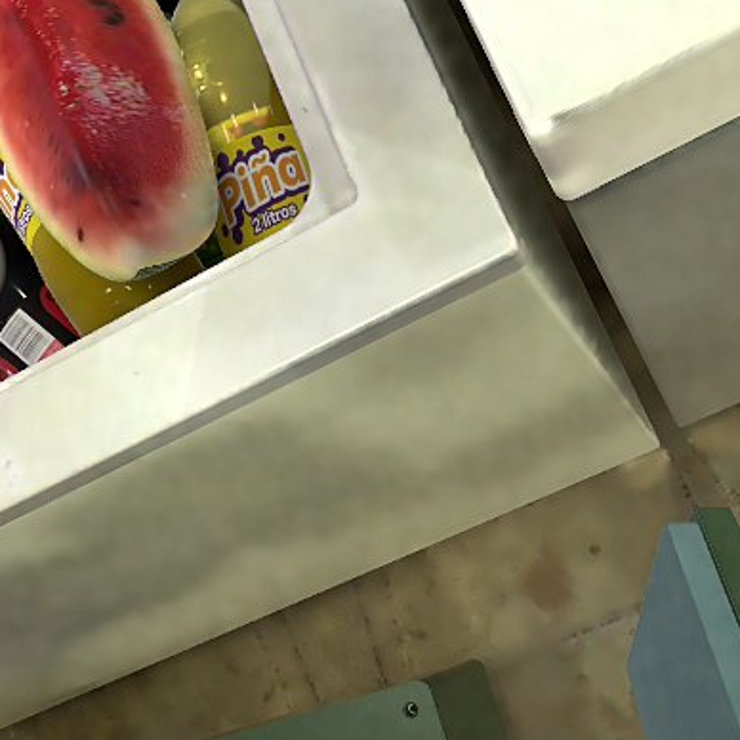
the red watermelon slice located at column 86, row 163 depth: 0.601 m
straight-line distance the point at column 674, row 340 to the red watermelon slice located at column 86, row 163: 0.362 m
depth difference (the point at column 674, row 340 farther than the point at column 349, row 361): 0.230 m
